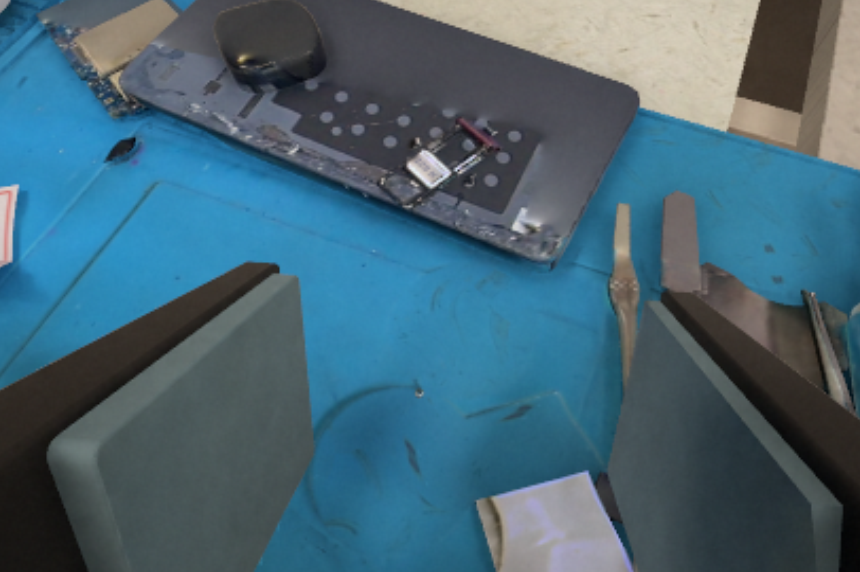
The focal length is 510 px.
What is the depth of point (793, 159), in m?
0.168
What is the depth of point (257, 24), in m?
0.165
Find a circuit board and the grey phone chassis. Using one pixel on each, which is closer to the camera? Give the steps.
Circuit board: pixel (81, 24), depth: about 18.4 cm
Grey phone chassis: pixel (543, 153), depth: about 15.8 cm
Compare the depths: 15.8 < 18.4
Closer to the camera: grey phone chassis
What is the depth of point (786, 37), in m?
0.417
